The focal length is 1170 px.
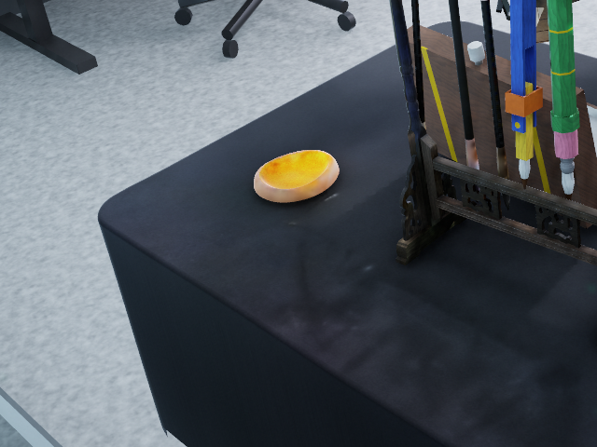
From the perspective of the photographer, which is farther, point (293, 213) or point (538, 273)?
point (293, 213)

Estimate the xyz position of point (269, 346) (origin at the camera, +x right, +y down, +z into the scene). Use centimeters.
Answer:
(-3.0, 12.7, 121.0)

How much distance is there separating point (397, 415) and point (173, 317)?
40.6cm

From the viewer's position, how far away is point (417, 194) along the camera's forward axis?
123.4 cm

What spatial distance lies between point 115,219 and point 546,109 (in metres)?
0.55

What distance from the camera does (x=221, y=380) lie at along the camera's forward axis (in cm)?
136.0

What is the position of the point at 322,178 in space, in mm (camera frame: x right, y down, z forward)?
(28, -54, 1392)

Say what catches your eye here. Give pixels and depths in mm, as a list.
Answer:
- blue brush (522, 69): 1057 mm
- black hanging brush (471, 151): 1181 mm
- thick green cylinder (558, 10): 996 mm
- round dish (313, 169): 1434 mm

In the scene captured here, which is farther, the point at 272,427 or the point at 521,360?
the point at 272,427

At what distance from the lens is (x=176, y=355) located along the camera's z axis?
1.44m

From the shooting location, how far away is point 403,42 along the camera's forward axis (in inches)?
45.30

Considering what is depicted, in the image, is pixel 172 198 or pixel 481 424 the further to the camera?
pixel 172 198

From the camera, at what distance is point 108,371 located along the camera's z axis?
2391 mm

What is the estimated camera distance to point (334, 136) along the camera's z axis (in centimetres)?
150.9

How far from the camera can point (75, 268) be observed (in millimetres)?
2736

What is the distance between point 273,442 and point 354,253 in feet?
0.78

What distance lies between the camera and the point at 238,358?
1.29 m

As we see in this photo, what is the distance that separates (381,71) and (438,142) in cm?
28.8
